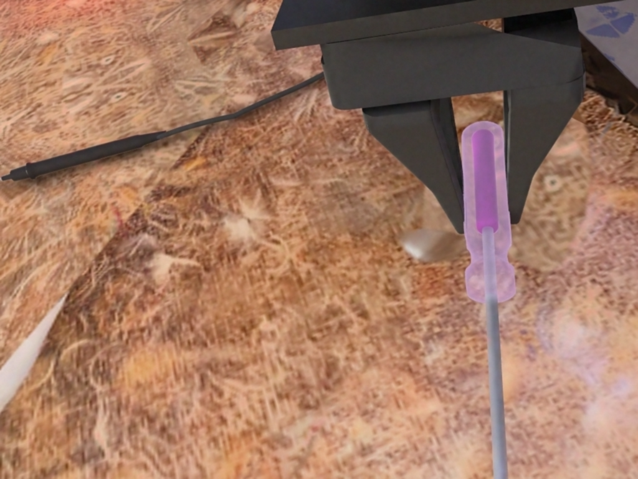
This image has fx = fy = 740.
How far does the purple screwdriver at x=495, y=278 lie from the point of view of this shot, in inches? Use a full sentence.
The purple screwdriver at x=495, y=278 is at a depth of 9.6 inches.

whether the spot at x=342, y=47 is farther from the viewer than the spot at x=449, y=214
Nope

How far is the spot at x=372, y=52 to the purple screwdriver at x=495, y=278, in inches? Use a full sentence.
From the spot at x=372, y=52 to the purple screwdriver at x=495, y=278 it is 3.4 inches.

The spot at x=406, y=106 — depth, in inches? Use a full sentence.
Along the camera's viewing axis, the spot at x=406, y=106 is 8.4 inches out.

